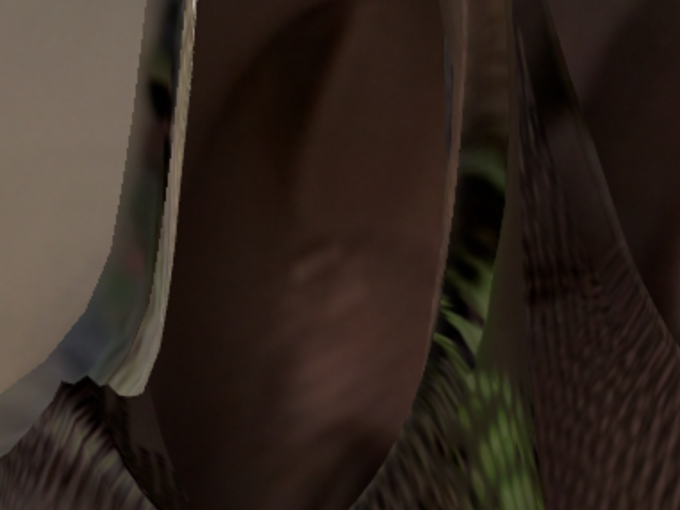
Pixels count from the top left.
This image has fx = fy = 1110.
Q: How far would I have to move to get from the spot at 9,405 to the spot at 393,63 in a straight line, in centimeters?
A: 9.8 centimeters
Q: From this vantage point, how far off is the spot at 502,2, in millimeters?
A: 151 millimeters
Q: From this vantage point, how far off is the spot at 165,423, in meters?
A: 0.180 meters
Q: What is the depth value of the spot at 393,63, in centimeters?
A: 19.5 centimeters
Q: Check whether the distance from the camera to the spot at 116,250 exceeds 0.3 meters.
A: no
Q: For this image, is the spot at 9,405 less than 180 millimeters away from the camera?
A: yes
